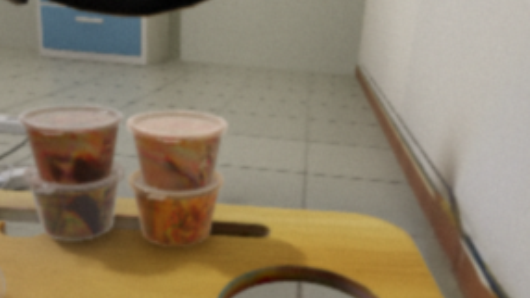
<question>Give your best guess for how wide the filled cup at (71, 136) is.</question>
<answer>1.7 in</answer>
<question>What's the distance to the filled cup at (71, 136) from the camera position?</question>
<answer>10.4 in</answer>
